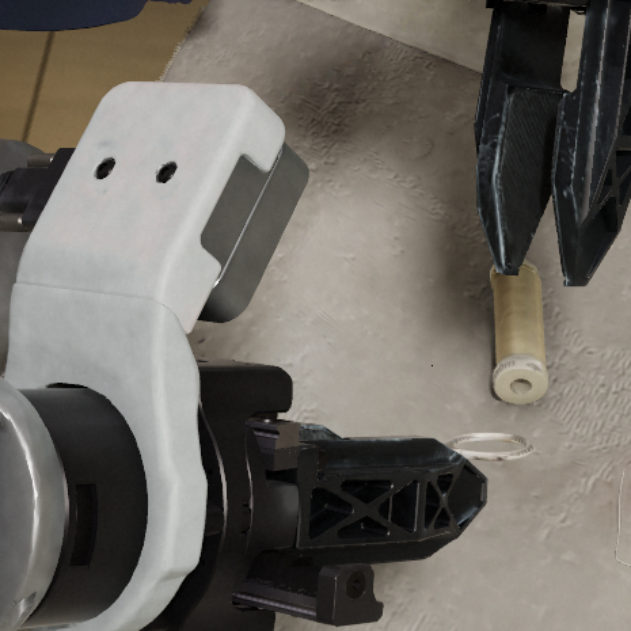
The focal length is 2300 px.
Question: Estimate depth: the pale yellow thread spool at (512, 371).
(A) 411mm (B) 753mm
Answer: (B)

Question: Which has the larger depth value, the point at (350, 543) or the point at (364, 630)?
(A) the point at (350, 543) (B) the point at (364, 630)
Answer: (B)

Question: So is the point at (295, 596) further from the camera than 900mm, would you say?
(A) Yes (B) No
Answer: (B)

